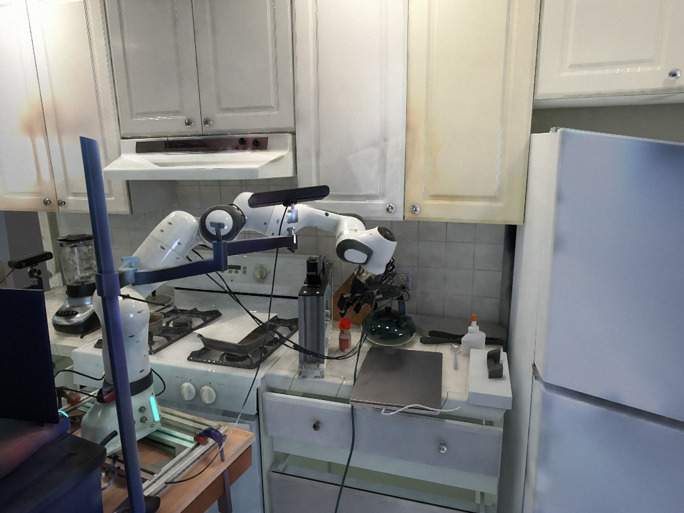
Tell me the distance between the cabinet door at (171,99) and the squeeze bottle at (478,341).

About 4.7 ft apart.

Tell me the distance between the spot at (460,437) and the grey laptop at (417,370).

About 0.8 ft apart.

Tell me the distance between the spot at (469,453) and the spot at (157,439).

About 2.8 ft apart.

